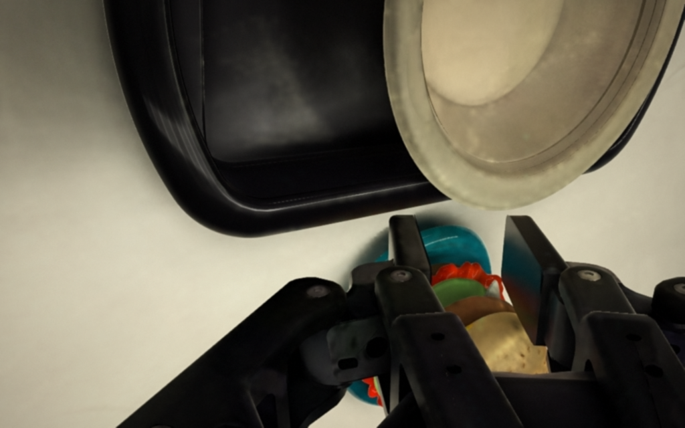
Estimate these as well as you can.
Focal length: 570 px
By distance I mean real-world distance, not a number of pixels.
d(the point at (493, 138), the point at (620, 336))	158 mm
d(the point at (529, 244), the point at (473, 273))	113 mm
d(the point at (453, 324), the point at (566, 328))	41 mm
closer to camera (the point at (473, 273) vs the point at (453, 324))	The point at (453, 324)
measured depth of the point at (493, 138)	244 mm
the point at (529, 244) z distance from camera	147 mm
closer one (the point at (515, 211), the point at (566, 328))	The point at (566, 328)
